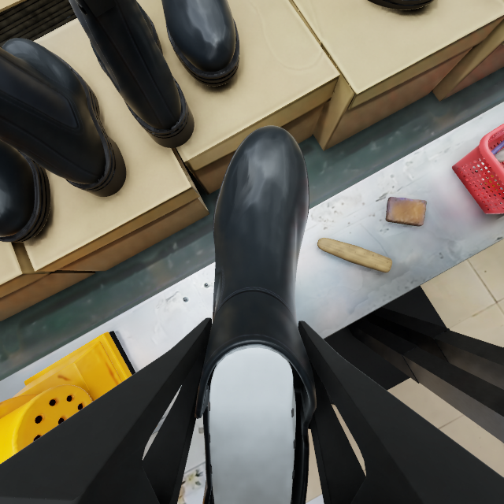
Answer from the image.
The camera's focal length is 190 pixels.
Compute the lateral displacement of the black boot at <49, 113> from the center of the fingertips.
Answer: Looks like 21.1 centimetres to the left.
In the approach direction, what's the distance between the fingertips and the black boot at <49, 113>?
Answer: I'd say 14.5 centimetres.
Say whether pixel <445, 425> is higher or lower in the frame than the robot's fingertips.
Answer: In the frame, pixel <445, 425> appears lower than the robot's fingertips.
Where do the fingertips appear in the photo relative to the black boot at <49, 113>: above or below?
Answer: The fingertips appear below the black boot at <49, 113> in the photo.
